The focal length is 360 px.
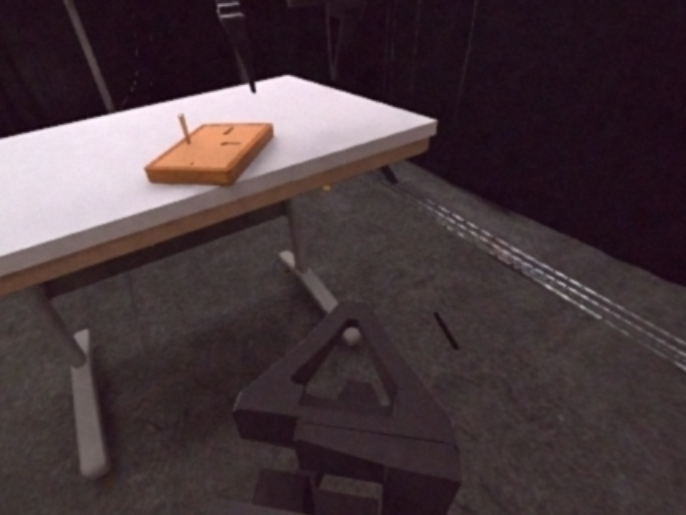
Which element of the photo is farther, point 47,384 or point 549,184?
point 549,184

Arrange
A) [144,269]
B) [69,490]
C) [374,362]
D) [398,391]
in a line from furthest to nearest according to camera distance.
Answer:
[144,269], [69,490], [374,362], [398,391]

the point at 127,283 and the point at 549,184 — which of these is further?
the point at 549,184

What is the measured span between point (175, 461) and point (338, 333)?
0.948 m

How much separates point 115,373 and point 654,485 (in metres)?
1.389

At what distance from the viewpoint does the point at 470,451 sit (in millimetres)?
904

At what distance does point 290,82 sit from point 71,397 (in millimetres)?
1089

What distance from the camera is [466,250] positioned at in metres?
1.540

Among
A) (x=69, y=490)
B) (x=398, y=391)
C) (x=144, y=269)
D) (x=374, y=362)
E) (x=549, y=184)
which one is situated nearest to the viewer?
(x=398, y=391)

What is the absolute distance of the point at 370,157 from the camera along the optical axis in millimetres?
543

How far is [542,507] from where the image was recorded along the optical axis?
32.21 inches

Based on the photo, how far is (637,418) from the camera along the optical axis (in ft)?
3.231

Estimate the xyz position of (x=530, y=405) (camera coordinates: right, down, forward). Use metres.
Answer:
(0.467, 0.382, 1.004)

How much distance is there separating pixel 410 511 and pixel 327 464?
0.027 meters

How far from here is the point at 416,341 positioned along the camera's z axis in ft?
3.830

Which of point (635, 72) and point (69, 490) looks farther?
point (635, 72)

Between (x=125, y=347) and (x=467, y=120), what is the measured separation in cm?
171.9

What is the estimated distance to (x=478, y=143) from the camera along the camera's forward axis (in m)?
1.765

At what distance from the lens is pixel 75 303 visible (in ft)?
4.285

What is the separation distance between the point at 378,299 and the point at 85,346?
3.163 feet

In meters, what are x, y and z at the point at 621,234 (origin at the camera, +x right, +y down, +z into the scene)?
(0.957, -0.079, 1.429)

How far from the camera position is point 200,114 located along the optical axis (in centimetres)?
68.4

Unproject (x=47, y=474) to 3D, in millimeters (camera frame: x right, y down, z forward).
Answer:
(-751, 549, 817)
